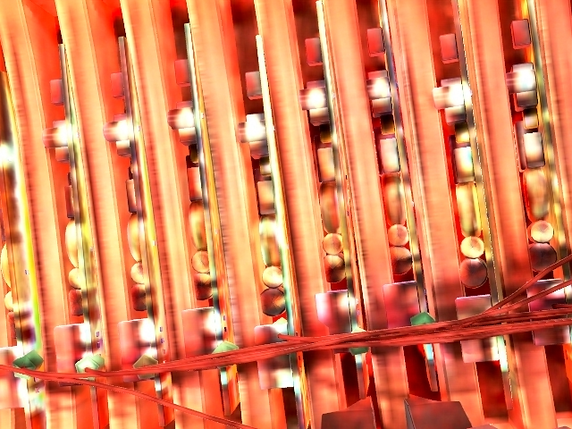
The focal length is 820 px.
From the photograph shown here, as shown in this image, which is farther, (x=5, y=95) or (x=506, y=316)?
(x=5, y=95)

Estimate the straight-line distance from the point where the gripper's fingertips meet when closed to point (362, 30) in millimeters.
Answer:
104

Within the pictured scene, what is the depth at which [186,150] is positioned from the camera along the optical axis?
0.759 feet

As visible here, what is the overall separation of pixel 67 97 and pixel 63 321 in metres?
0.060

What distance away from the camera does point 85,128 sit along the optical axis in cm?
21.9

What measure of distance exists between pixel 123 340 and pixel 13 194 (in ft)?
0.163

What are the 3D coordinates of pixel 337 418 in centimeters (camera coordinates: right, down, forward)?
(1.2, 4.7, 18.7)

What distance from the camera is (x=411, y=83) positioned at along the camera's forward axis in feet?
0.686

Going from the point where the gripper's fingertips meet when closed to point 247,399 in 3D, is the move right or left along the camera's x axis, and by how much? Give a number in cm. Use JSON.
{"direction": "left", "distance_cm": 3.8}

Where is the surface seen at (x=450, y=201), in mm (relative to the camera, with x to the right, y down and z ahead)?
(42, -3, 210)

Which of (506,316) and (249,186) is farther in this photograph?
(249,186)

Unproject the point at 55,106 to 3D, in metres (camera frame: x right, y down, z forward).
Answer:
(-0.066, -0.031, 0.232)

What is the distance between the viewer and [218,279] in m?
0.214

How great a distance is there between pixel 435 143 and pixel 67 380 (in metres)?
0.112

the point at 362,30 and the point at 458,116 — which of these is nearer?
the point at 458,116

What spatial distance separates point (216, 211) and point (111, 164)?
31 millimetres

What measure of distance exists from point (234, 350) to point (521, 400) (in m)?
0.073

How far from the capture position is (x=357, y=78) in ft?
0.690

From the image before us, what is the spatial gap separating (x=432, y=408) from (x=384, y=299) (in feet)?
0.106

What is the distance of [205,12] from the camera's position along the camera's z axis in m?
0.212

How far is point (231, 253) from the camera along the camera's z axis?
21.5 centimetres

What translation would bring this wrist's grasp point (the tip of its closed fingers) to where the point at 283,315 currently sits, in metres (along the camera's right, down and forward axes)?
(-0.028, -0.024, 0.004)

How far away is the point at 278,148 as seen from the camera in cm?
21.3

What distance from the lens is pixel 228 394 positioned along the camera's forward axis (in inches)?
8.26
